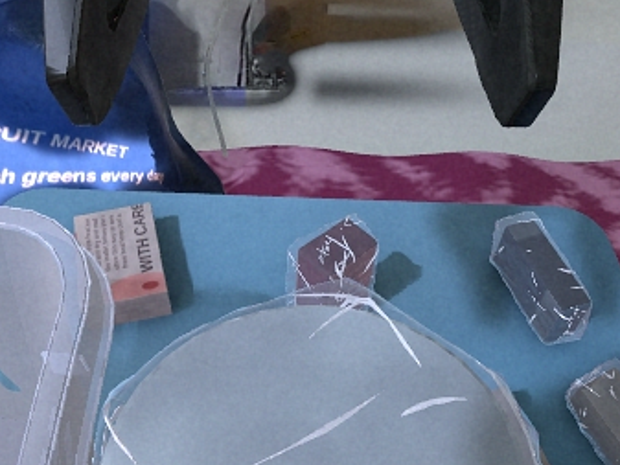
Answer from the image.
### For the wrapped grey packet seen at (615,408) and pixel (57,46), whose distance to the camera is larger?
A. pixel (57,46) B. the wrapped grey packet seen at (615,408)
B. the wrapped grey packet seen at (615,408)

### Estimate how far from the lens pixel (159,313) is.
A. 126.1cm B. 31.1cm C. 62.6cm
B. 31.1cm

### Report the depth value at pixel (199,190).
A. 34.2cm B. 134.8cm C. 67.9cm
C. 67.9cm

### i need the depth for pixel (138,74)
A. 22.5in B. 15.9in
A. 22.5in

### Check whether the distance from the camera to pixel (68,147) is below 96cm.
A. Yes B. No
A. Yes

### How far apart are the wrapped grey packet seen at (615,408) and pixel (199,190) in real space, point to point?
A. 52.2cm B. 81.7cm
A. 52.2cm

